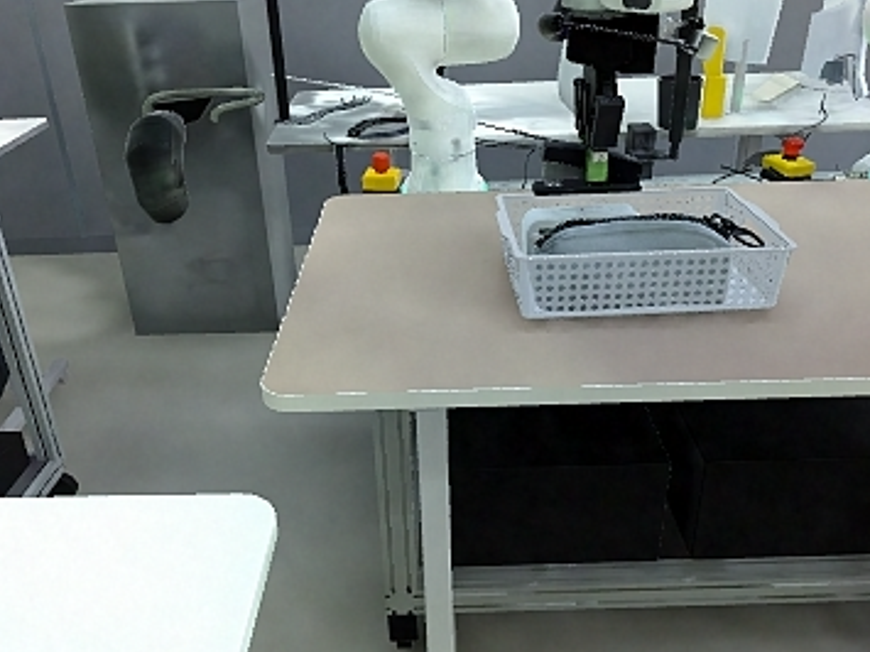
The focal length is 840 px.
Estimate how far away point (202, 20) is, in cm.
241.8
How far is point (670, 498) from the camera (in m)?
1.718
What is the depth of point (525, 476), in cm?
149.0
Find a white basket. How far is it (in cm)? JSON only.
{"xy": [528, 283], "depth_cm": 85.8}
